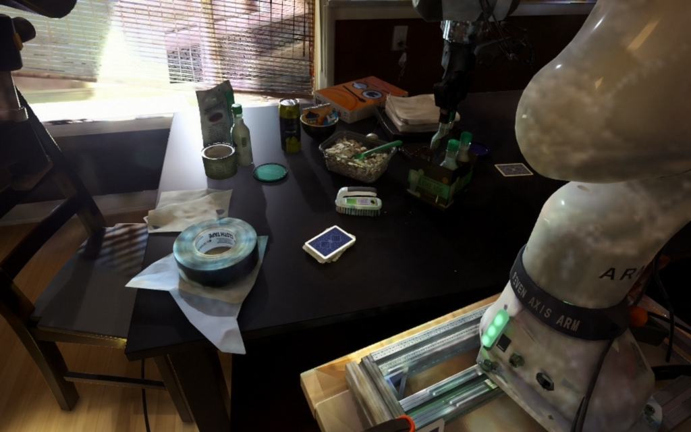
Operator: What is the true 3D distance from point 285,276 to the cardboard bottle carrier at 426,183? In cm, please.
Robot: 40.7
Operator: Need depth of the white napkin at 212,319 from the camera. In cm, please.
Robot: 65.0
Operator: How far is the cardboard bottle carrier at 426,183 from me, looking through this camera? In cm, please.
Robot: 93.3
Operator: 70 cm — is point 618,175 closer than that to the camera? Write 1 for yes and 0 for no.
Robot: 1
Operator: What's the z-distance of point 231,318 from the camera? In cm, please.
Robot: 65.8
